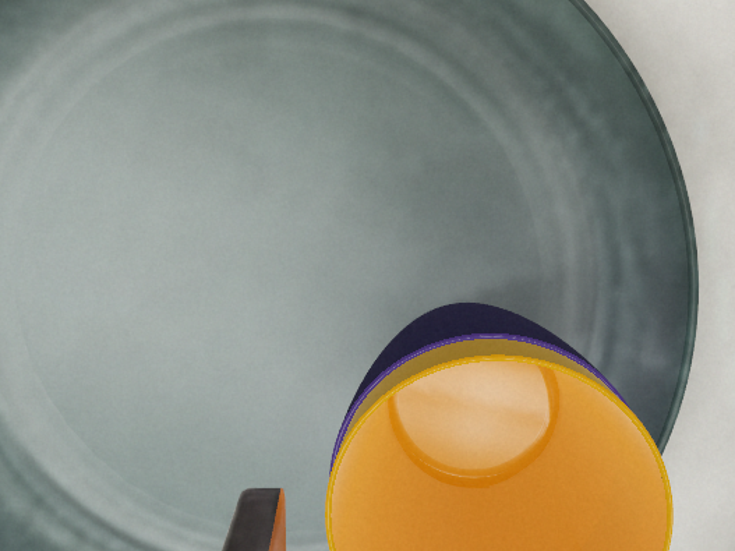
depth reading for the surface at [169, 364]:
31.2 cm
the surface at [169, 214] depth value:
30.0 cm
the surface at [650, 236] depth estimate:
28.4 cm
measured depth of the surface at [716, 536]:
33.0 cm
